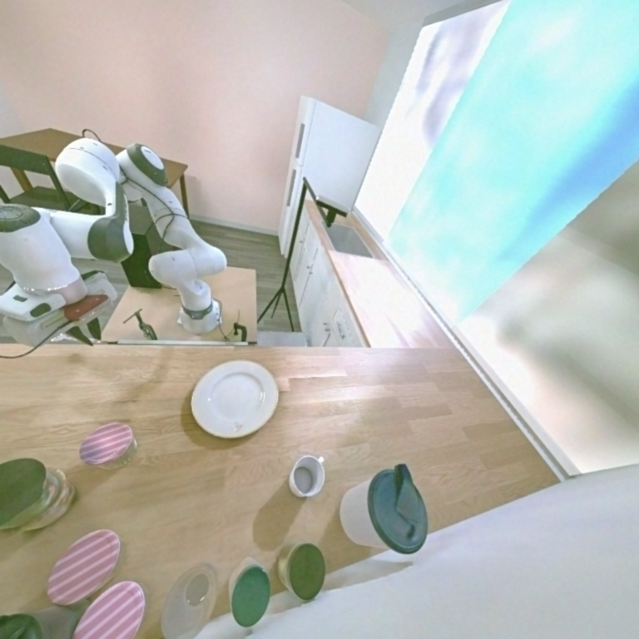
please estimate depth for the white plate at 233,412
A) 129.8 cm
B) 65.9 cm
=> B) 65.9 cm
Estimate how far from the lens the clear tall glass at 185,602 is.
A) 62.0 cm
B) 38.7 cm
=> B) 38.7 cm
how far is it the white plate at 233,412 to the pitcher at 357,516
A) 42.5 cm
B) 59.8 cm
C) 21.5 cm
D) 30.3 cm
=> A) 42.5 cm
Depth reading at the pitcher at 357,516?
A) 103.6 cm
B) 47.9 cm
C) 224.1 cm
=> B) 47.9 cm
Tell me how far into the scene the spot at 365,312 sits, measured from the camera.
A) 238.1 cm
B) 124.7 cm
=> B) 124.7 cm
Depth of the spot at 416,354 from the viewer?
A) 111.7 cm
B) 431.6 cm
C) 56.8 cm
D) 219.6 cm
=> A) 111.7 cm
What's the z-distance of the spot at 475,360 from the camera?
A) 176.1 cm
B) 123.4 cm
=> B) 123.4 cm
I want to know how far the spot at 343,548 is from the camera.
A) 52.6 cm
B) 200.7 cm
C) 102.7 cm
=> A) 52.6 cm
